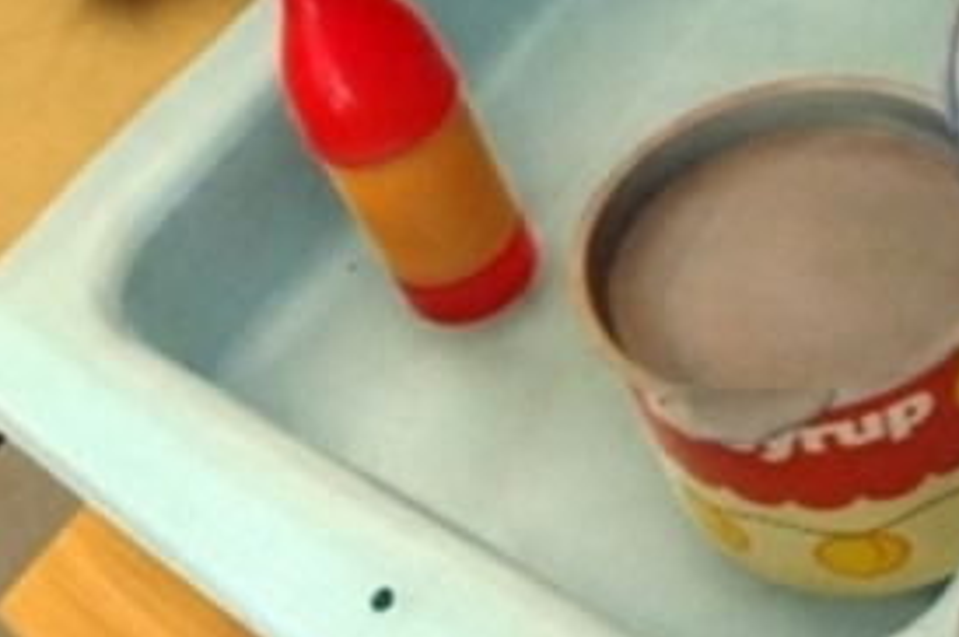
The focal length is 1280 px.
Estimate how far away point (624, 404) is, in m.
0.252
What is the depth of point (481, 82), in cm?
33.6
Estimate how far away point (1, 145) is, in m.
0.550
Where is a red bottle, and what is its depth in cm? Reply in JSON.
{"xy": [341, 78], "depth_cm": 23.8}
